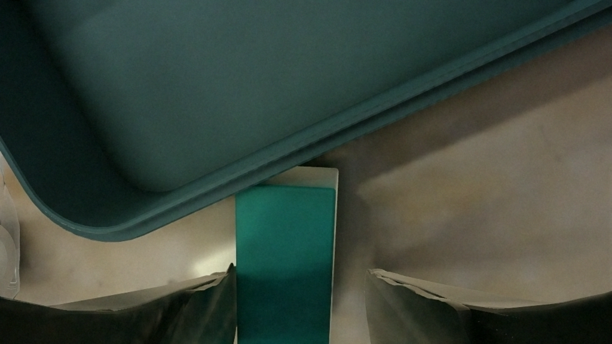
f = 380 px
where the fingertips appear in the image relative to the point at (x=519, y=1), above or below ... Below
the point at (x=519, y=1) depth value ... 100 mm
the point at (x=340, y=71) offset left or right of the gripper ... Right by 11 mm
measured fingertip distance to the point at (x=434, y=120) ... 55 mm
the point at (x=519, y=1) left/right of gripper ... Right
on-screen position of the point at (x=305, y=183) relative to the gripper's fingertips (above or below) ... Above
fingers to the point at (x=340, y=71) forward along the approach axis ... 32 mm
